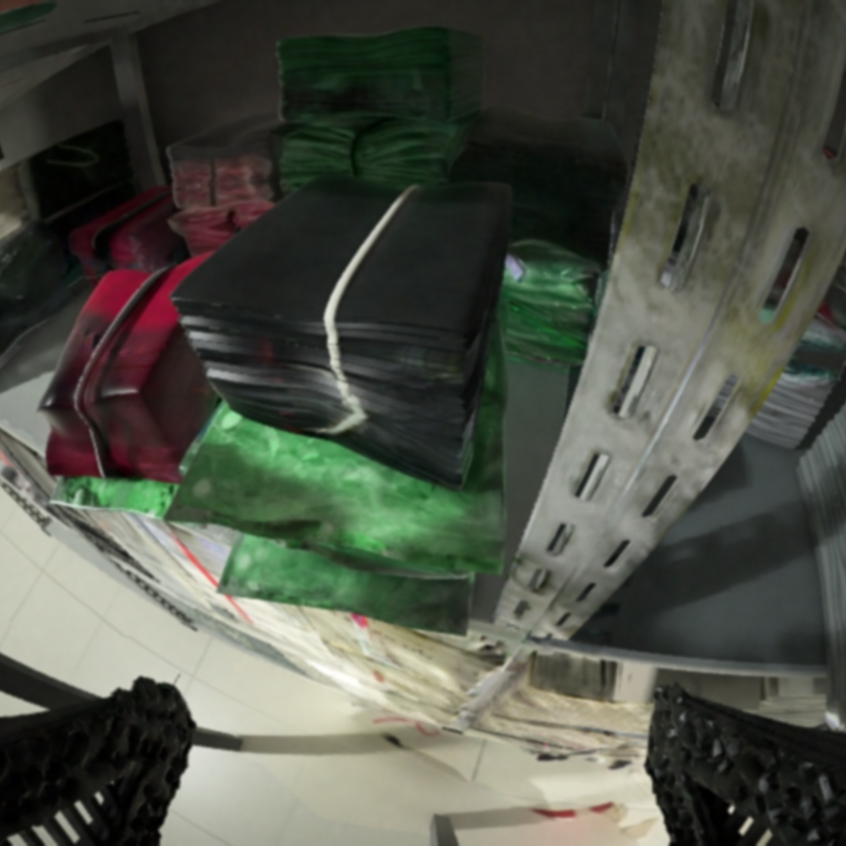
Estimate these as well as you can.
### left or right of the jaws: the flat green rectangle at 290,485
Left

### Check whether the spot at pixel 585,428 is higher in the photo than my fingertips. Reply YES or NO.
YES

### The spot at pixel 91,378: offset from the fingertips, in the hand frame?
11.9 in left, 2.9 in up, 10.4 in forward

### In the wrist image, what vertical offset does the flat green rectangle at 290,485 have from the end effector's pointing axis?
0.1 in up

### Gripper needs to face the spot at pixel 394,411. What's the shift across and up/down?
0.6 in left, 1.8 in up

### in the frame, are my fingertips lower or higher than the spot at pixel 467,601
Lower

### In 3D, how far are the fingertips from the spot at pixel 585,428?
4.4 in

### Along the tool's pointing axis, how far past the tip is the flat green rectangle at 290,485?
7.3 in

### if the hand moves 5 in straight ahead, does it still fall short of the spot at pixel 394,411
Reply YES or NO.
YES

